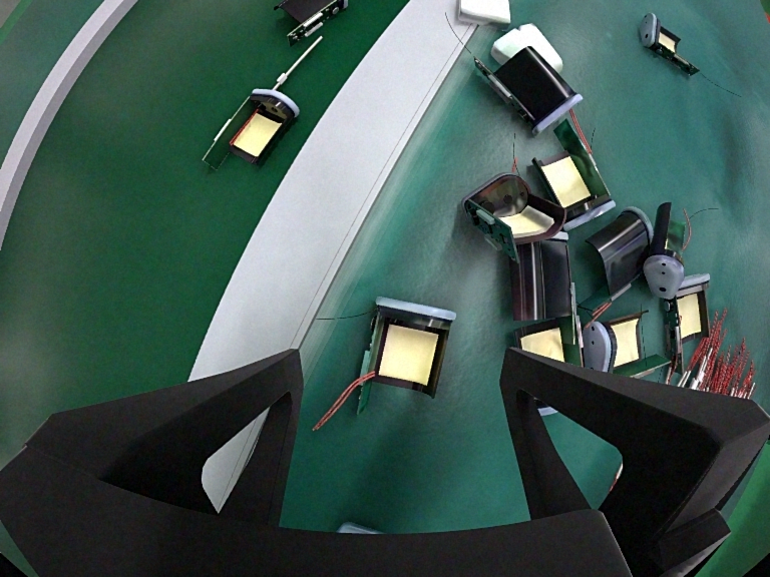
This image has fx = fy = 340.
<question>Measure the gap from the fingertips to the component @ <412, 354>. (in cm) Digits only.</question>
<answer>5.6</answer>
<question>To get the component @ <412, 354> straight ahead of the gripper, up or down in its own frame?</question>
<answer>down</answer>
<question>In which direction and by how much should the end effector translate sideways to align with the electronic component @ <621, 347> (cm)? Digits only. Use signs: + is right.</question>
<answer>12.3</answer>
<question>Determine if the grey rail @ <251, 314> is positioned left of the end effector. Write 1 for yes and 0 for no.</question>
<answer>1</answer>
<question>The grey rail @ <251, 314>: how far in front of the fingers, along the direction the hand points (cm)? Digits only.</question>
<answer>6.1</answer>
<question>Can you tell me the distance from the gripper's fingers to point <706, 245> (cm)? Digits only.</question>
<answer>22.5</answer>
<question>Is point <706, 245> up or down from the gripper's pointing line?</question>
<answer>up</answer>
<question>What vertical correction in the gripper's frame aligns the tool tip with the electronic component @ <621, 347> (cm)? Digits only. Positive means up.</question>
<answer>-2.6</answer>
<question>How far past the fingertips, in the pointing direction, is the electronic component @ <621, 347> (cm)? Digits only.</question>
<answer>4.6</answer>
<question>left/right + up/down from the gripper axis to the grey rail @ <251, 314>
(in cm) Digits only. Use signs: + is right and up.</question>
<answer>[-7.4, -1.1]</answer>
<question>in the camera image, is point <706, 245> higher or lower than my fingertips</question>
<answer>higher</answer>
